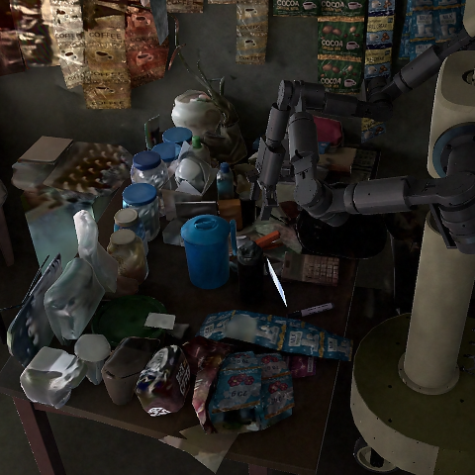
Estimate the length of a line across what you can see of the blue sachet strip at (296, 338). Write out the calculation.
Real size: about 38.9 cm
Opposite edges: (204, 324), (352, 347)
Size in the image = sqrt((352 - 204)^2 + (347 - 324)^2) = 150 px
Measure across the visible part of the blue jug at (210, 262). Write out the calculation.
Real size: about 12.0 cm
Opposite edges: (188, 265), (229, 261)
Size in the image = sqrt((229 - 188)^2 + (265 - 261)^2) = 41 px
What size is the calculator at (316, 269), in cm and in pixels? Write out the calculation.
Real size: about 16.4 cm
Opposite edges: (283, 266), (338, 272)
Size in the image = sqrt((338 - 283)^2 + (272 - 266)^2) = 55 px
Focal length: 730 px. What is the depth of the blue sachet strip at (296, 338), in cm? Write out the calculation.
Distance from the camera = focal length * real size / size in the image = 730 * 38.9 / 150 = 189.3 cm
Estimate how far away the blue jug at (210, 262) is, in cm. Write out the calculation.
Distance from the camera = focal length * real size / size in the image = 730 * 12.0 / 41 = 213.7 cm
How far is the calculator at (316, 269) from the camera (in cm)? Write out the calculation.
Distance from the camera = focal length * real size / size in the image = 730 * 16.4 / 55 = 217.7 cm
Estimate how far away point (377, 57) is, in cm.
237.8
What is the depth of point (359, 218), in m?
2.17
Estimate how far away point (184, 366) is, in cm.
178.5
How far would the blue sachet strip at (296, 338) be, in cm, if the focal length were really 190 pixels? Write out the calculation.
Distance from the camera = focal length * real size / size in the image = 190 * 38.9 / 150 = 49.3 cm
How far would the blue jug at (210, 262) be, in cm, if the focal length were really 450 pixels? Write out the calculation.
Distance from the camera = focal length * real size / size in the image = 450 * 12.0 / 41 = 131.7 cm
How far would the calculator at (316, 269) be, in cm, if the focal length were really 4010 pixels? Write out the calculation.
Distance from the camera = focal length * real size / size in the image = 4010 * 16.4 / 55 = 1195.7 cm
